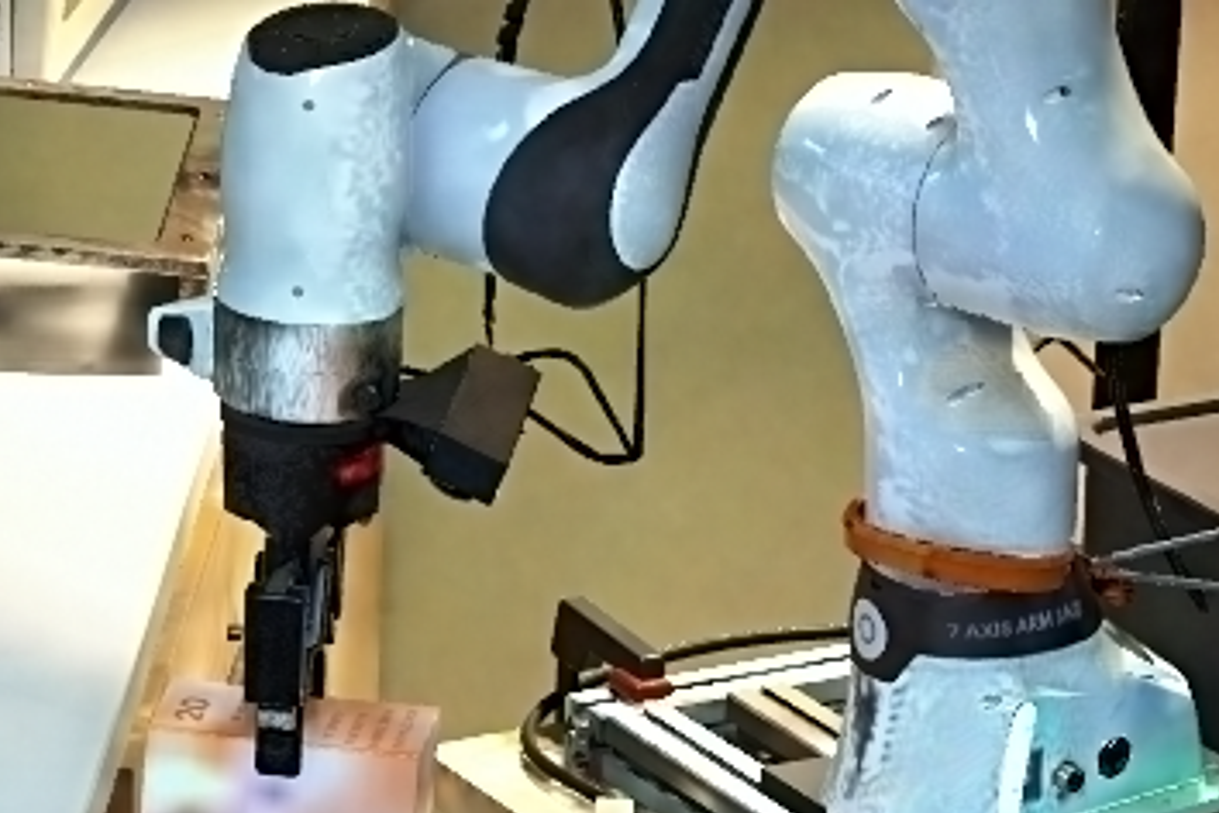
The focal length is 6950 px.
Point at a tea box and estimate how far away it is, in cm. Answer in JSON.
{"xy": [359, 804], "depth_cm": 324.6}
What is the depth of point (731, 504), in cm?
518.8
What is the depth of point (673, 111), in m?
3.17
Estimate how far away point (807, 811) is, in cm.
371.1
